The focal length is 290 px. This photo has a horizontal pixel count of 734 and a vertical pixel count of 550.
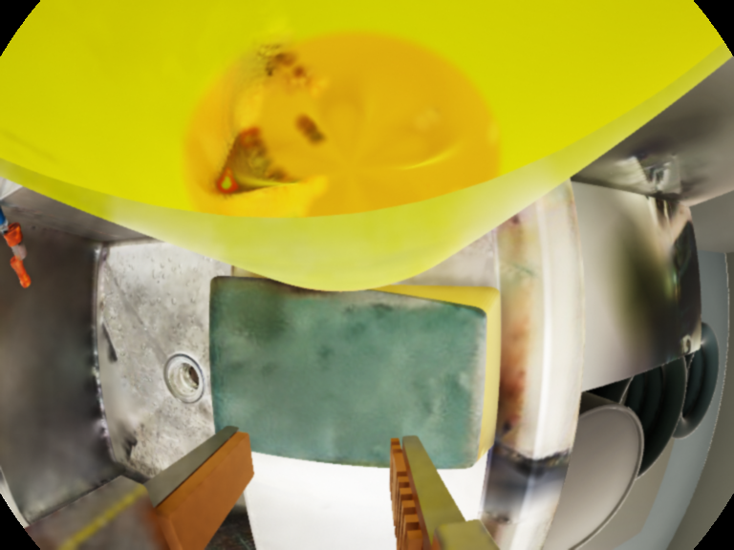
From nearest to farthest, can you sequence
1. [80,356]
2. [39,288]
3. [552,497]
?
1. [552,497]
2. [39,288]
3. [80,356]

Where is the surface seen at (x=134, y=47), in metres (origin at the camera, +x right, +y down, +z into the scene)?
(-0.069, -0.067, 0.048)

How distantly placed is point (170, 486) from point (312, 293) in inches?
3.42

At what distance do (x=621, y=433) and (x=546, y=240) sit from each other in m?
0.601

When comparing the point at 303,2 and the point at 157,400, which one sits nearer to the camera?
the point at 303,2

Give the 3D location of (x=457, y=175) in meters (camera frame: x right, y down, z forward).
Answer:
(0.039, -0.043, 0.118)

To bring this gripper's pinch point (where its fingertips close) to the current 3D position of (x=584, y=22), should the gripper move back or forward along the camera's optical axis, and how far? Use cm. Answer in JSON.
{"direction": "back", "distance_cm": 2.7}

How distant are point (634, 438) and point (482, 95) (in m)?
0.722

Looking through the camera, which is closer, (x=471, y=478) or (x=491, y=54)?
(x=491, y=54)

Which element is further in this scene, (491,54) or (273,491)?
(273,491)

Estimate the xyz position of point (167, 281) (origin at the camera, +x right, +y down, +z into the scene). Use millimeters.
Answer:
(-343, 11, 427)

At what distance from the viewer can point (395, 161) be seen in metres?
0.137

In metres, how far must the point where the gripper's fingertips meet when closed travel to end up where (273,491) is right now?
0.096

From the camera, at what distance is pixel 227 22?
0.075m

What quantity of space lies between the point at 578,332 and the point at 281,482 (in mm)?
168

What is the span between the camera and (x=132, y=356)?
415mm

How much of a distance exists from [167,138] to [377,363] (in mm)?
114

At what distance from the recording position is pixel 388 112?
130mm

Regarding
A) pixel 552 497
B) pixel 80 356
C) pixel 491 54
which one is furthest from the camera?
pixel 80 356

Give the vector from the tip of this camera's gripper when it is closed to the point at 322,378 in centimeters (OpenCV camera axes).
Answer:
(-0.5, -0.7, 4.7)

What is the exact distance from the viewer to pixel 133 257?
42.9cm

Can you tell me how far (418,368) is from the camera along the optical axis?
0.108 metres

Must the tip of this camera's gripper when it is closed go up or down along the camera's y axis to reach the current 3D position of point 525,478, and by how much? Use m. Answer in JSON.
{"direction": "down", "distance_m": 0.056}

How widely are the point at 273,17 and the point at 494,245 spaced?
5.80 inches

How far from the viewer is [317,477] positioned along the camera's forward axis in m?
0.123

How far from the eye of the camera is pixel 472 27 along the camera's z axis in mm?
79

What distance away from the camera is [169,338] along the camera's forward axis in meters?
0.424
